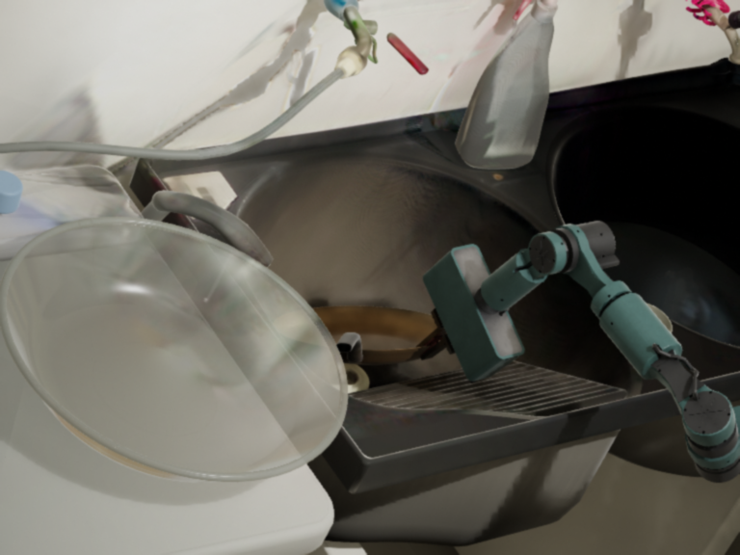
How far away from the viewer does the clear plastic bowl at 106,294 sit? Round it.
about 12 ft
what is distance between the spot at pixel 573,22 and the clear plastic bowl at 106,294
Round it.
about 3 ft
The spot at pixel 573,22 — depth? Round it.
about 13 ft
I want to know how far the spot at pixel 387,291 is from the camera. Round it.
about 13 ft
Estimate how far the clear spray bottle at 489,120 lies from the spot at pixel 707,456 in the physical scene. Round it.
about 2 ft
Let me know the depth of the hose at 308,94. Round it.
about 12 ft
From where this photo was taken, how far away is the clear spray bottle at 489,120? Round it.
about 13 ft
